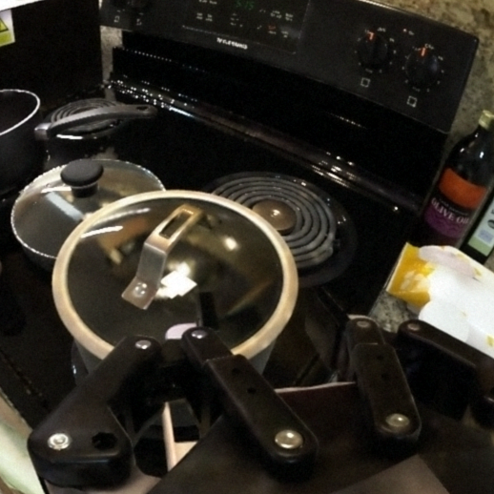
Compared with the fingertips, the olive oil bottle @ 478,174 sits off to the side by 36.1cm to the right.
The stove burner coil @ 282,198 lies at roughly 52.8cm from the camera.
Measured along the approach axis, the fingertips are short of the olive oil bottle @ 478,174 by 25.3cm.
